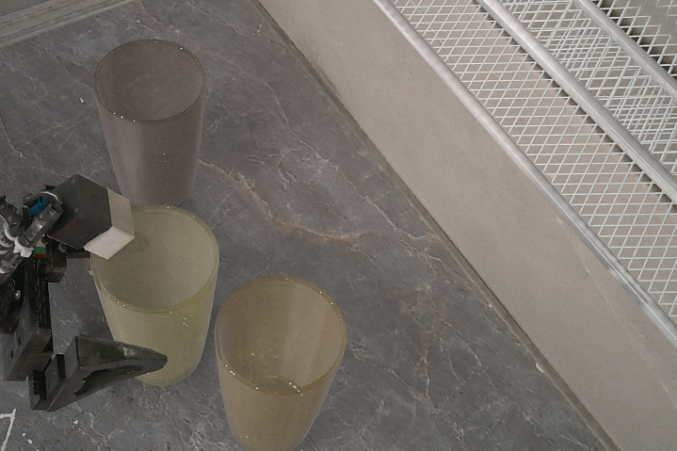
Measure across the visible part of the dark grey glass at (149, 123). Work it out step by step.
Actual span: about 7.6 cm
Edge pixels: (101, 123), (202, 123)
Apparent span = 202 - 101 = 101 px
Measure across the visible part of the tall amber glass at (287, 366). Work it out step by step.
Actual span: about 7.7 cm
Edge pixels: (217, 366), (338, 366)
Apparent span = 338 - 217 = 121 px
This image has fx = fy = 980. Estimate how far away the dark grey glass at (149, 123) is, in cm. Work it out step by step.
Distance from the camera = focal length * actual span / apparent span = 980 * 7.6 / 101 = 73.7 cm
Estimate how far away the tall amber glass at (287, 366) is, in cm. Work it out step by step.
Distance from the camera = focal length * actual span / apparent span = 980 * 7.7 / 121 = 62.4 cm
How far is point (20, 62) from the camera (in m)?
0.925
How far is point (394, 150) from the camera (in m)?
0.894
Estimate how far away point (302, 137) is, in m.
0.901
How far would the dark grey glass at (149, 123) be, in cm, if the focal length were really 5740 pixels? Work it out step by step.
Distance from the camera = focal length * actual span / apparent span = 5740 * 7.6 / 101 = 431.9 cm
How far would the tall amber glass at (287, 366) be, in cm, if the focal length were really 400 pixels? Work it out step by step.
Distance from the camera = focal length * actual span / apparent span = 400 * 7.7 / 121 = 25.5 cm
